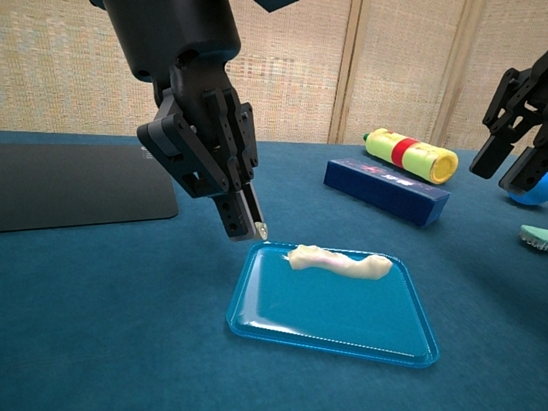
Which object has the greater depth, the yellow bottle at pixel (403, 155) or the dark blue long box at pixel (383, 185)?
Farther: the yellow bottle

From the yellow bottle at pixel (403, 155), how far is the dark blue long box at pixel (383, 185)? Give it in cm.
The distance is about 21.8cm.

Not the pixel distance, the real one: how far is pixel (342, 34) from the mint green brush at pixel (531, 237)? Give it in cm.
Close to 79.7cm.

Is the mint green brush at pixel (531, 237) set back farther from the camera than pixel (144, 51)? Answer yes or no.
Yes

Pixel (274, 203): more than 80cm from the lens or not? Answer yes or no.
No

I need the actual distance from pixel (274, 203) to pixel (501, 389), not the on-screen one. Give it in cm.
That's roughly 27.1cm.

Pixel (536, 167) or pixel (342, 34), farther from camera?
Looks like pixel (342, 34).

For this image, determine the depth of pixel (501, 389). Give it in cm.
Around 18.1cm.

